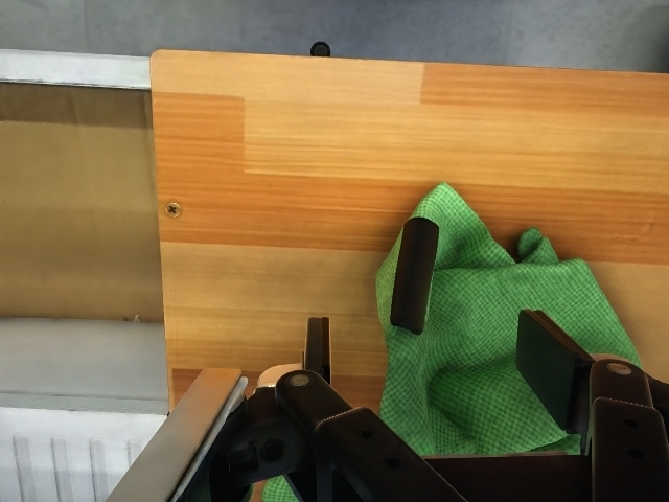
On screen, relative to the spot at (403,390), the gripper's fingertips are higher.
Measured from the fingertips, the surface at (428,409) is 3.7 cm away.
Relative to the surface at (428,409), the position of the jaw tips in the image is higher.
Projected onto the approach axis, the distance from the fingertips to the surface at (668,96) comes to 4.5 cm.
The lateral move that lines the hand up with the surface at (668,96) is 10.1 cm to the right.
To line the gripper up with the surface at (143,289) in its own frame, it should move 15.1 cm to the left and 4.1 cm down.
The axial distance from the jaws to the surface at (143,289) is 14.8 cm.
